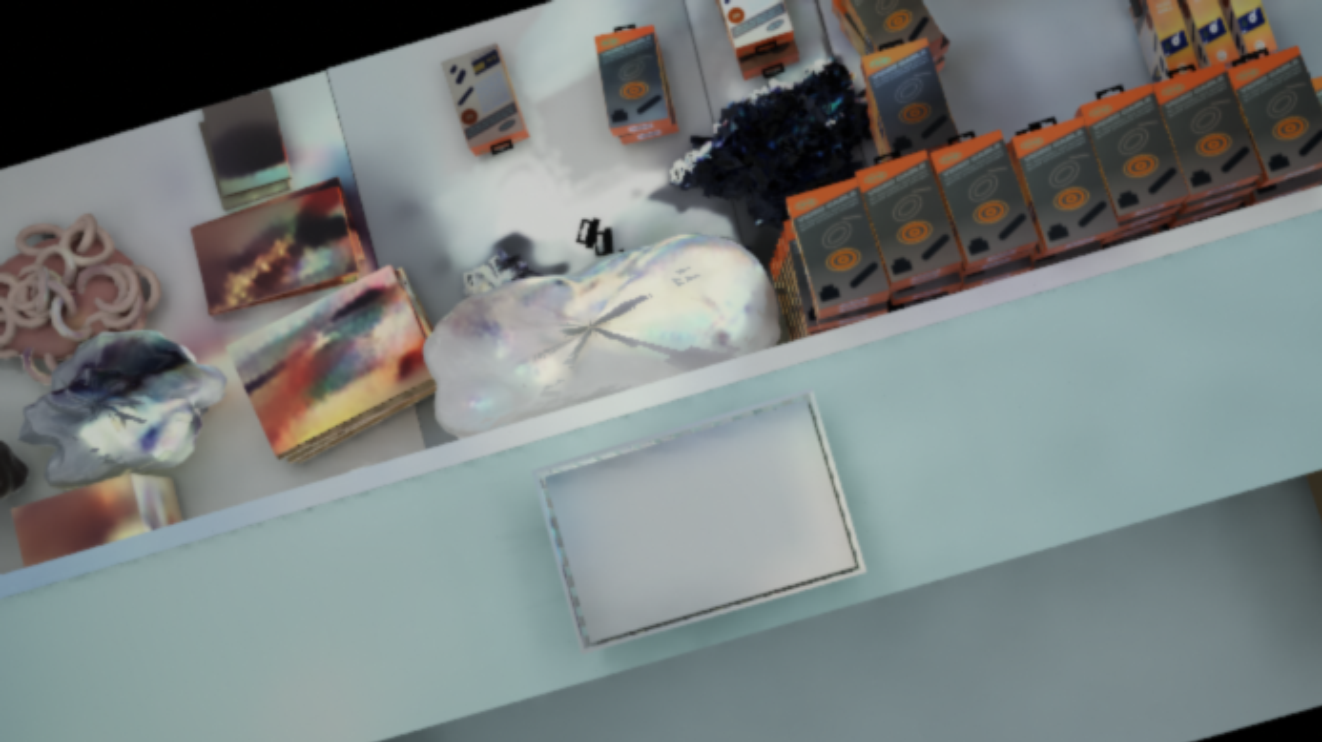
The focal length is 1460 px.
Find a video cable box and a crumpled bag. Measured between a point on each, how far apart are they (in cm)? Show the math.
Video cable box: pixel (630, 88), depth ≈ 236.7 cm
Crumpled bag: pixel (159, 416), depth ≈ 231.7 cm
Gap across the image ≈ 91.6 cm
Depth gap = 236.7 − 231.7 = 5.0 cm
Straight-line distance = √(gap across the image² + depth gap²) = √(91.6² + 5.0²) = 91.7 cm
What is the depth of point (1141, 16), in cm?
236.0
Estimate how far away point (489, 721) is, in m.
2.378
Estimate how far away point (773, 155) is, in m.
2.410
